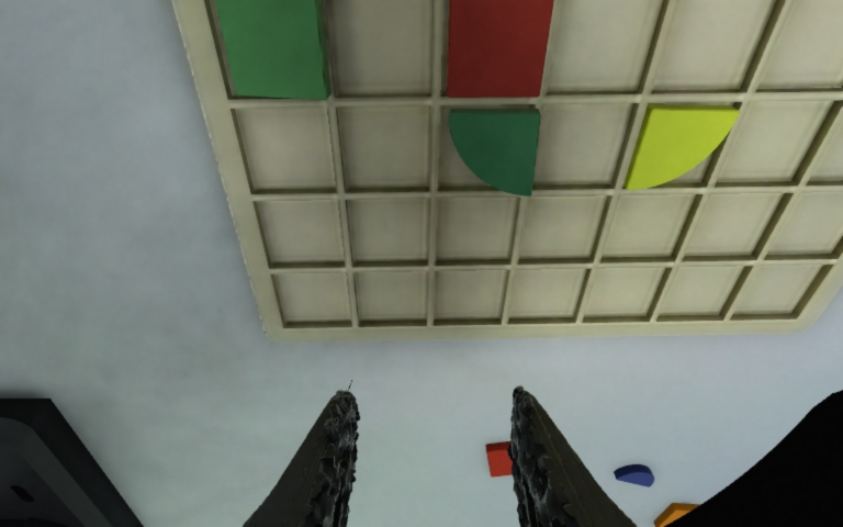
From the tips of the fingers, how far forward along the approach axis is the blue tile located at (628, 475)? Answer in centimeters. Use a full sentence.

Measured along the approach axis, the fingertips are short of the blue tile located at (628, 475) by 6.1 centimeters.

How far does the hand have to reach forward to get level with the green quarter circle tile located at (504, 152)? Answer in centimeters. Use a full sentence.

Along the gripper's pointing direction, the green quarter circle tile located at (504, 152) lies ahead of the fingertips by 5.8 centimeters.

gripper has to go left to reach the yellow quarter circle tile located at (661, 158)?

no

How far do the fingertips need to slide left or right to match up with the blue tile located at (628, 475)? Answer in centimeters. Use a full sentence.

The left-right offset of the blue tile located at (628, 475) with respect to the end effector is 11.2 centimeters to the right.

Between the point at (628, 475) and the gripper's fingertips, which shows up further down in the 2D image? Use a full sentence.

In the 2D image, the point at (628, 475) appears further down.

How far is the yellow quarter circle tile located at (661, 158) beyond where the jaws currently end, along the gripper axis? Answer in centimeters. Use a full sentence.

Projected onto the approach axis, the distance from the fingertips to the yellow quarter circle tile located at (661, 158) comes to 6.1 centimeters.

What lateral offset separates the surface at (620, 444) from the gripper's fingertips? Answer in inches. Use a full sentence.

Seen from the wrist camera, the surface at (620, 444) is offset from the fingertips by 4.1 inches to the right.

